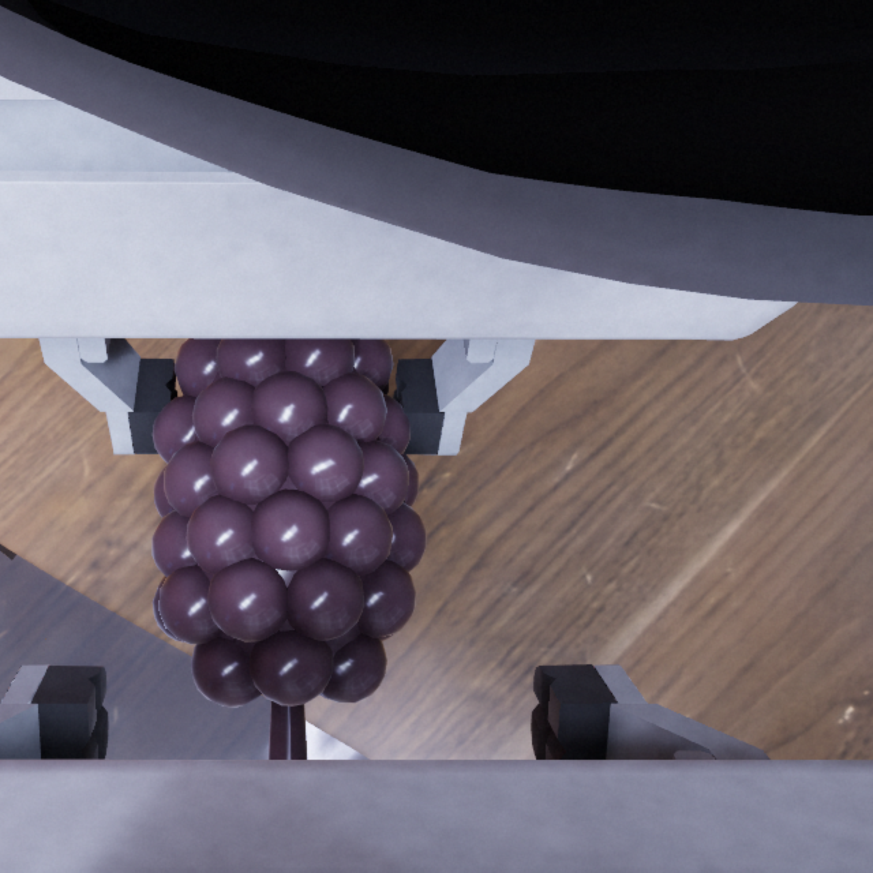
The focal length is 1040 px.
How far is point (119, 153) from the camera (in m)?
0.178
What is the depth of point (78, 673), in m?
0.181
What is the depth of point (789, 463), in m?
0.413
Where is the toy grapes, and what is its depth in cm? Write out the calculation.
Pixel: (277, 569)
Edges: (151, 549), (425, 549)
Size in pixels = 425 - 151 = 274 px
Real size ≈ 5.9 cm
Depth = focal length · real size / size in pixels = 1040 · 5.9 / 274 = 22.4 cm
